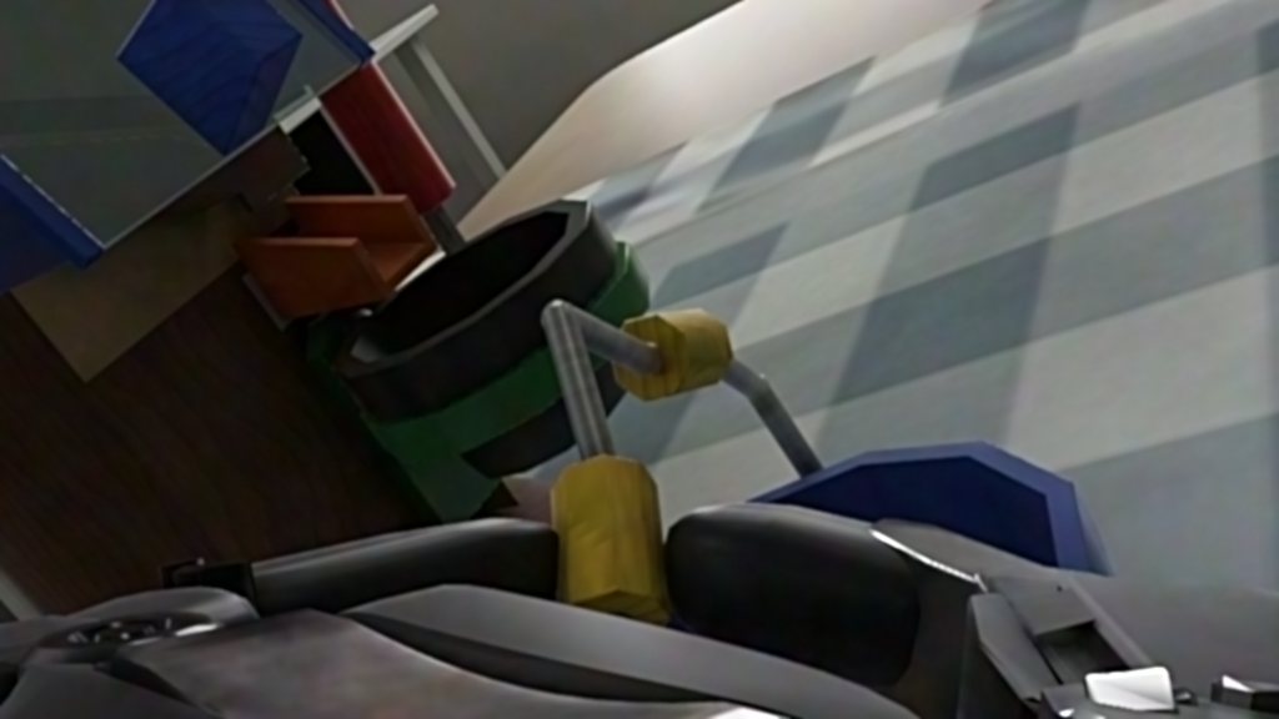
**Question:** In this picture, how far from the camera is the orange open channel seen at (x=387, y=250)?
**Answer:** About 31.1 cm.

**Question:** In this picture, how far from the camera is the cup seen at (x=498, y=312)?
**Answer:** About 26.9 cm.

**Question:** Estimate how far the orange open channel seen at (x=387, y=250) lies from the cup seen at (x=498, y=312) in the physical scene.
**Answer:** Around 5.4 cm, point to point.

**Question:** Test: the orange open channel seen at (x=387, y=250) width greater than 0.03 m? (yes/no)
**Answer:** Yes

